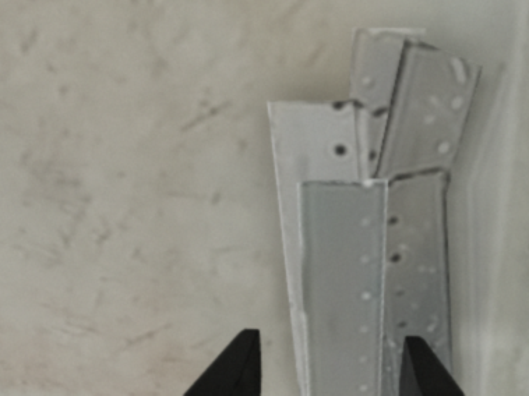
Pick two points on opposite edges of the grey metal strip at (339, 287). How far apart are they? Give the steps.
True size ≈ 1.5 cm
Edges: (301, 287), (383, 287)
Apparent size = 383 - 301 = 82 px
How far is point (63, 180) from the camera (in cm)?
10.4
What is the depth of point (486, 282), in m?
0.112
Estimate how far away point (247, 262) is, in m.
0.111
